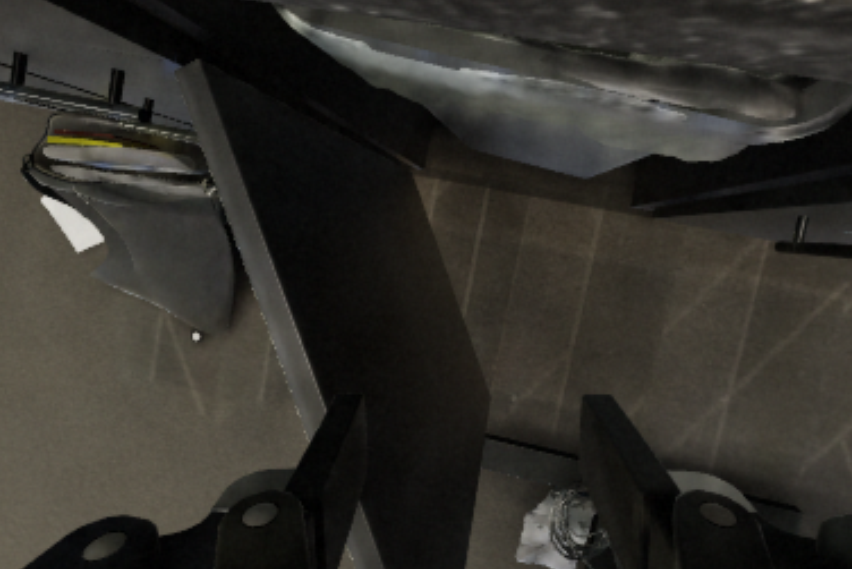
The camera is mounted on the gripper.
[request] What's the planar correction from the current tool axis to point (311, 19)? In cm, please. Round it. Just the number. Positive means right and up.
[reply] [-9, 16]
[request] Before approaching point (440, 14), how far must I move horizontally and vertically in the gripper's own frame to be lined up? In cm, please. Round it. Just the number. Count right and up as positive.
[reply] [-1, 10]
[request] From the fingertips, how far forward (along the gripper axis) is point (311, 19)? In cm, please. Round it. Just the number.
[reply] 21
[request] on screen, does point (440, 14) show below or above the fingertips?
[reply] above
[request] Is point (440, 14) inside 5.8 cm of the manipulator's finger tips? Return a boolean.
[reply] false
